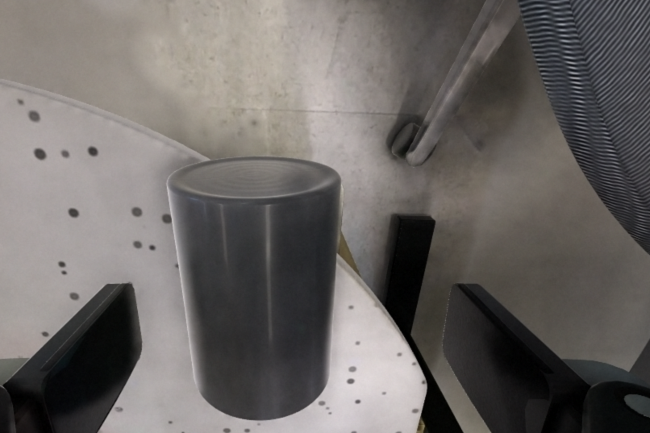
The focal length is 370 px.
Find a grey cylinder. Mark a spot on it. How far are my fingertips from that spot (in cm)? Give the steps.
Where the fingertips would meet: at (292, 299), depth ≈ 10.6 cm
Grey cylinder: at (249, 210), depth ≈ 7.3 cm
Ahead = object depth - fingertip depth = 7.3 - 10.6 = -3.3 cm
Right of the fingertips ≈ -0.9 cm
Down from the fingertips ≈ -2.3 cm
Straight-line distance = √(ahead² + right² + down²) = √((-3.3)² + (-0.9)² + (-2.3)²) = 4.1 cm
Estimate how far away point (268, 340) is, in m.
0.087
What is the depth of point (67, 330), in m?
0.071
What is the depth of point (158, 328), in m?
0.137
